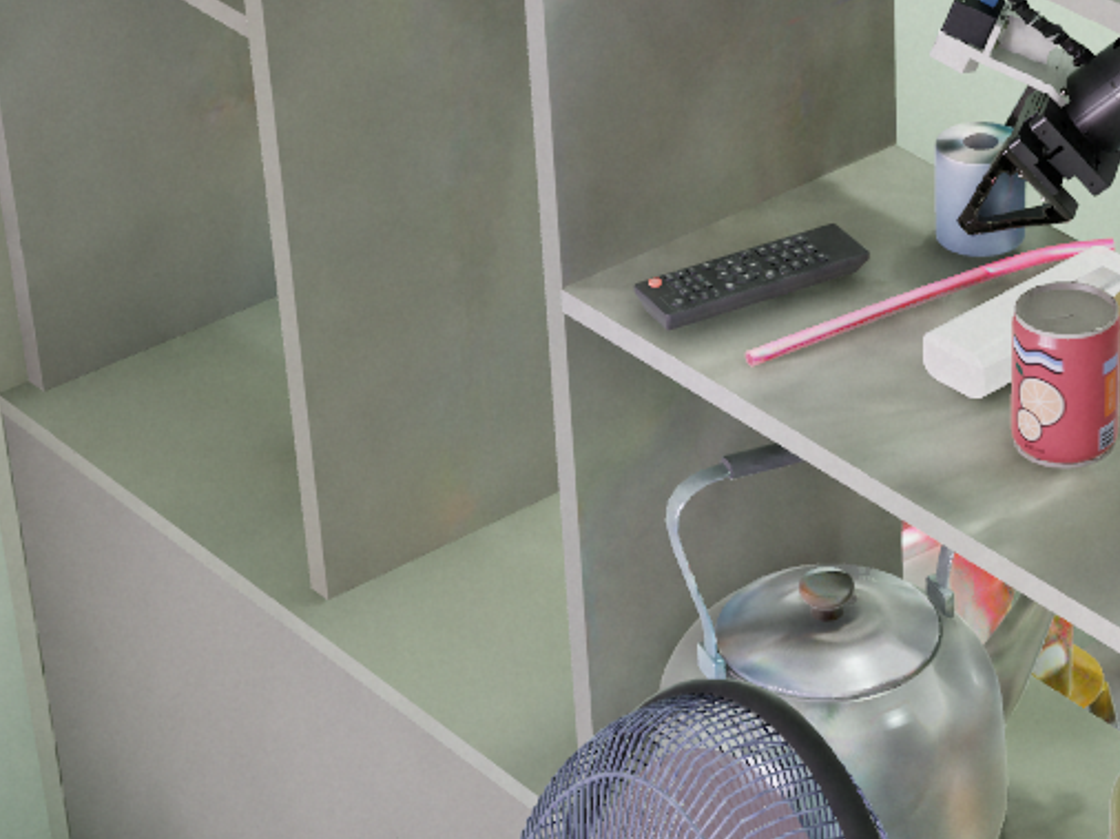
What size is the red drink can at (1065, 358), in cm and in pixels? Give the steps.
Real size ≈ 10.9 cm
Edge pixels: (1065, 281), (1065, 468)
Size in pixels = 468 − 281 = 187 px
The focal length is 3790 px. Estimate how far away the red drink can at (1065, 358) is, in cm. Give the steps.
Distance from the camera = focal length × real size / size in pixels = 3790 × 10.9 / 187 = 220.9 cm
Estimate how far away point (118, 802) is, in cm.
314.0
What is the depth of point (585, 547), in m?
2.481
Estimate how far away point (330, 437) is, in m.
2.714
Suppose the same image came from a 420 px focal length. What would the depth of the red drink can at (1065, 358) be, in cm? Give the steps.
Distance from the camera = focal length × real size / size in pixels = 420 × 10.9 / 187 = 24.5 cm
